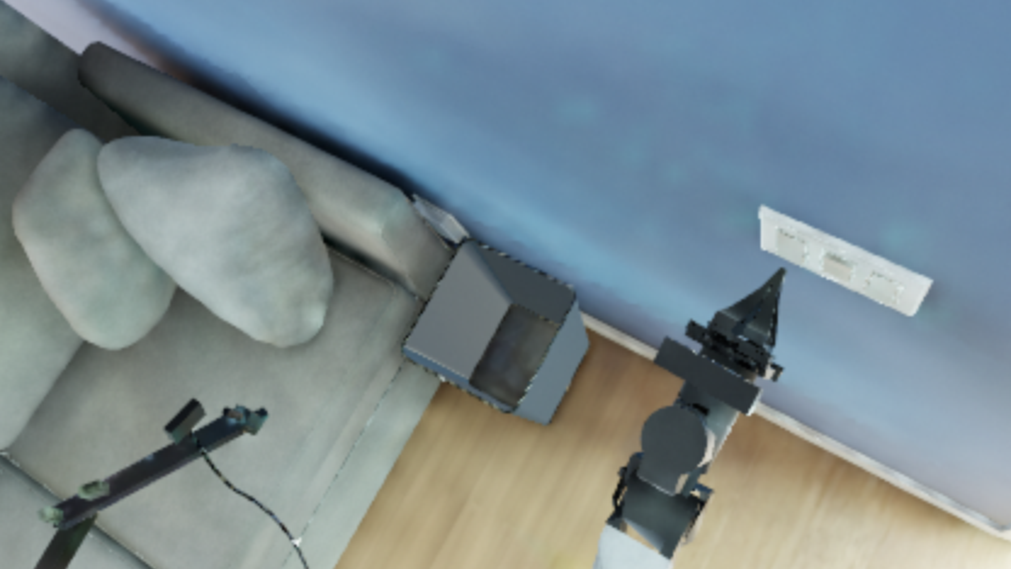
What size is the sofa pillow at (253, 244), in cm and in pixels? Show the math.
Physical size ≈ 43.9 cm
Opposite edges: (135, 136), (325, 310)
Size in pixels = √((325 - 135)² + (310 - 136)²) = 258 px
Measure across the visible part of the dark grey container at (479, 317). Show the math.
Physical size ≈ 27.3 cm
Opposite edges: (469, 395), (536, 268)
Size in pixels = √((536 - 469)² + (395 - 268)²) = 144 px
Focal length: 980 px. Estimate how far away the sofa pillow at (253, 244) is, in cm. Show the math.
Distance = focal length × physical size / size in pixels = 980 × 43.9 / 258 = 166.8 cm
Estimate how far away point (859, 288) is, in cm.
95.9
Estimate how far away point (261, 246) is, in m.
1.650
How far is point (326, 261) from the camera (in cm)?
176.5
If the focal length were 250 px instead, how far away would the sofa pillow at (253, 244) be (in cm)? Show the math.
Distance = focal length × physical size / size in pixels = 250 × 43.9 / 258 = 42.5 cm
